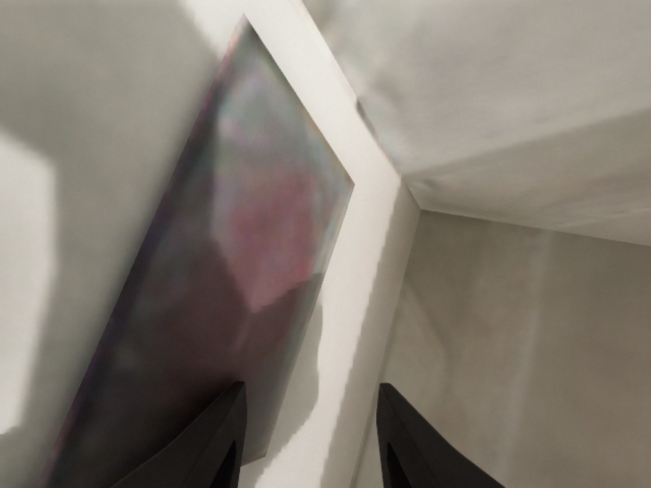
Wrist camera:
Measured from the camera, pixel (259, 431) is 4.8 inches away.
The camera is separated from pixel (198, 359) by 3.3 inches.
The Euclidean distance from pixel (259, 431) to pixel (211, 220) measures 3.1 inches.
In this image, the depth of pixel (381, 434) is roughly 3.8 inches.
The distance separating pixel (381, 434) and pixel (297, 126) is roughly 3.5 inches.
